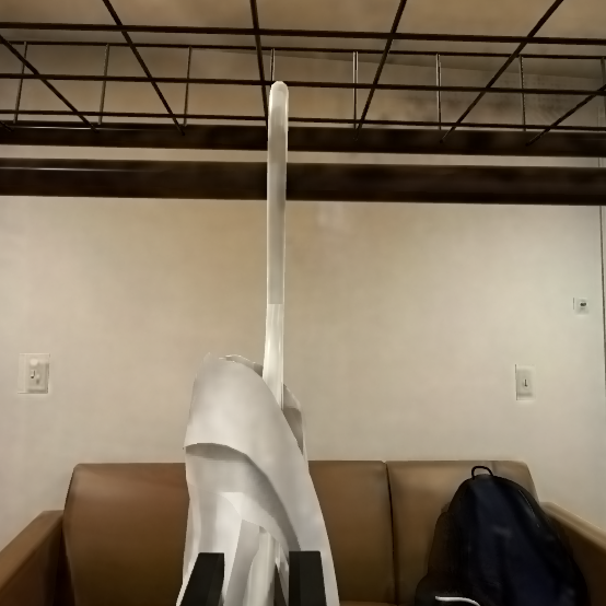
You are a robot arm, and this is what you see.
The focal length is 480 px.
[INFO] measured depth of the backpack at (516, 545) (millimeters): 1630
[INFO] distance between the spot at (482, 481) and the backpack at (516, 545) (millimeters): 214
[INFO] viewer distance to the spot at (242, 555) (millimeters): 108
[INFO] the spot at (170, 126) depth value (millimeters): 312
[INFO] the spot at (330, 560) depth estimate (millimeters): 135
